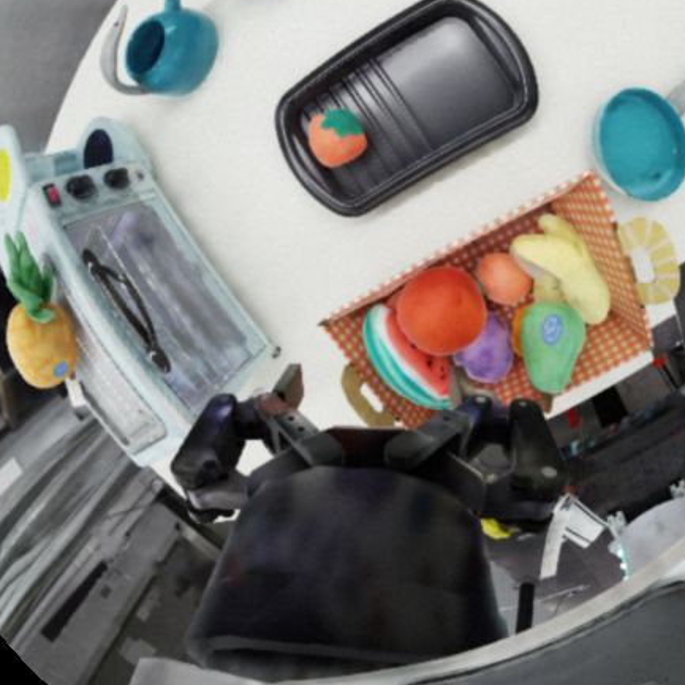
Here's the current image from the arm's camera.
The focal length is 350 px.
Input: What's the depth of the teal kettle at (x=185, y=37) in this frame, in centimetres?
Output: It's 25.9 centimetres away.
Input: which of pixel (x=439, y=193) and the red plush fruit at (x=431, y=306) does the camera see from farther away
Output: That would be pixel (x=439, y=193).
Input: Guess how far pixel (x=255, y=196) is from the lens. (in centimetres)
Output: Pixel (x=255, y=196) sits about 38.5 centimetres away.
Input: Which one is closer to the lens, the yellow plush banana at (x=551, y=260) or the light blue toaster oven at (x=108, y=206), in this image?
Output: The yellow plush banana is nearer.
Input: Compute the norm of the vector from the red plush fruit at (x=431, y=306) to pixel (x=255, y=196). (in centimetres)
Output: The distance is about 25.7 centimetres.
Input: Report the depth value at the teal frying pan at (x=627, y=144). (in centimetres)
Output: Looks like 22.4 centimetres.
